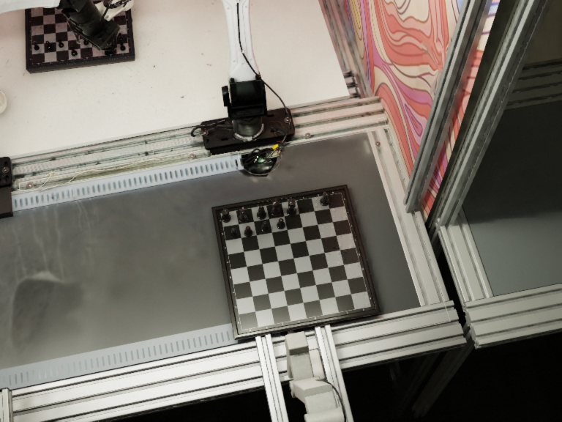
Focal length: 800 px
So how far is the spot at 143,12 from the chess board at 318,281 (m)? Digits only.
0.81

Estimate the real-world distance between the spot at 251,231 and the spot at 346,358. I need it in m. Digits only.
0.32

Is the spot at 143,12 nearer to the camera than the chess board at 318,281, or the other way round?
chess board at 318,281

The spot at 251,231 is less than 0.7 m from camera, true? Yes or no?
no

